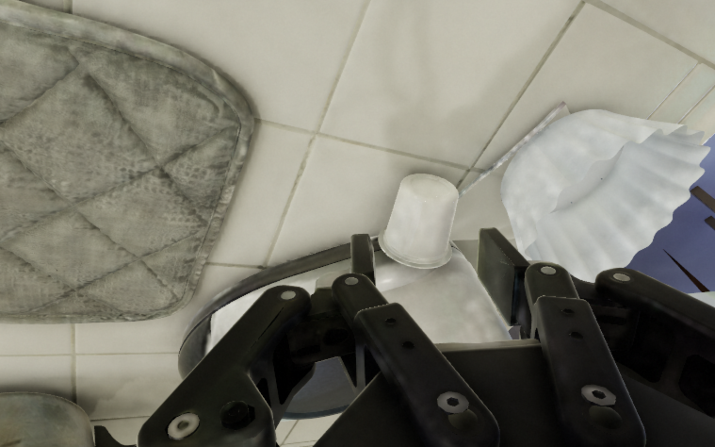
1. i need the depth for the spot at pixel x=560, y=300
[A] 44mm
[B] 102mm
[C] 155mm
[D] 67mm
B
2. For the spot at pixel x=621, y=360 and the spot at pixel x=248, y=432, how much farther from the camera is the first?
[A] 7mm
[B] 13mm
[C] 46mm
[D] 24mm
C
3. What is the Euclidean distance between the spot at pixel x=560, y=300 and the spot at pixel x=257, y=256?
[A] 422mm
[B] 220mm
B
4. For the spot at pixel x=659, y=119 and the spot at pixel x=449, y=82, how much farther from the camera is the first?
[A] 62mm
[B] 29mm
A
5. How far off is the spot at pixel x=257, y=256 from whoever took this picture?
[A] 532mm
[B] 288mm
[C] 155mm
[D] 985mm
B
